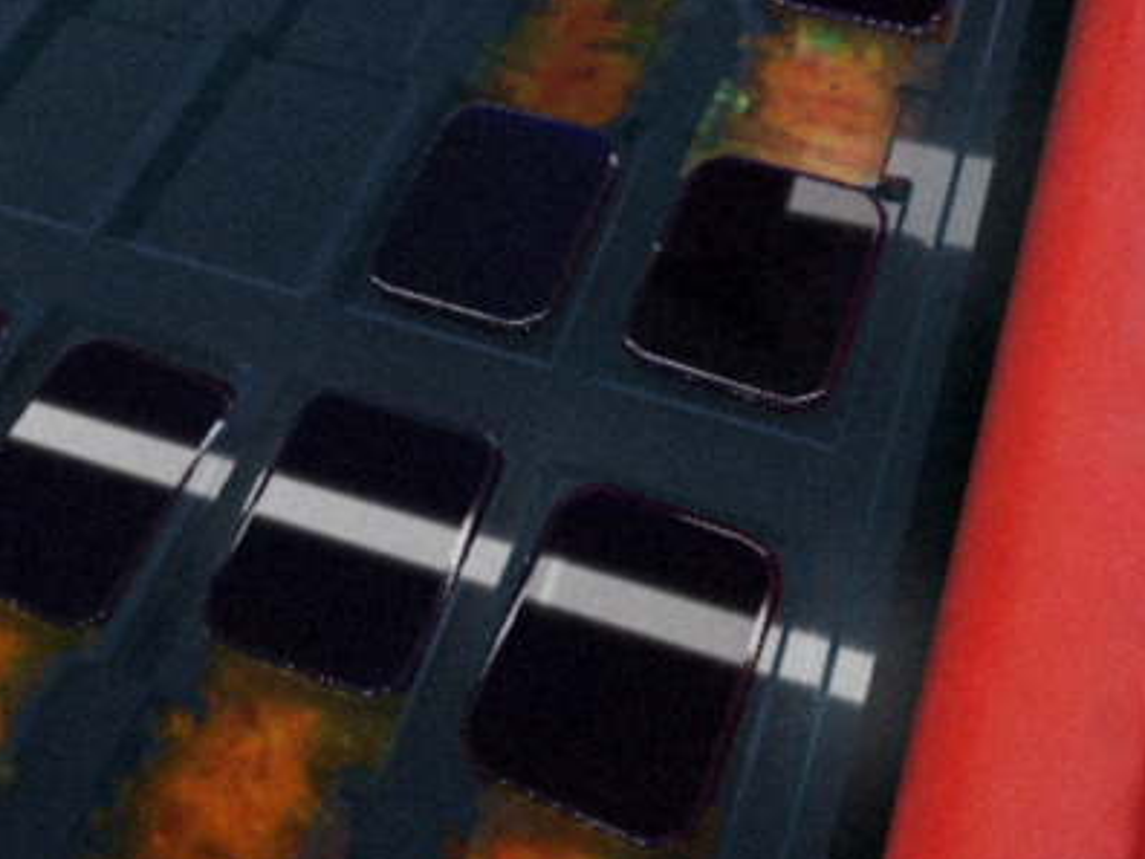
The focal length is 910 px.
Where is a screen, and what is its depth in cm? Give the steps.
Position in the image: (591, 736)
Opposite edges: (561, 814), (693, 512)
Apparent span = √((693 − 561)² + (814 − 512)²) = 330 px
Actual span ≈ 4.0 cm
Depth = focal length × actual span / apparent span = 910 × 4.0 / 330 = 11.0 cm
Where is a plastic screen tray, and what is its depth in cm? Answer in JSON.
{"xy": [157, 148], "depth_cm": 15.5}
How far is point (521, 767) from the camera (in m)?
0.111
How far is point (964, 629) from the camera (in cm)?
9.9
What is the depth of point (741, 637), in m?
0.115
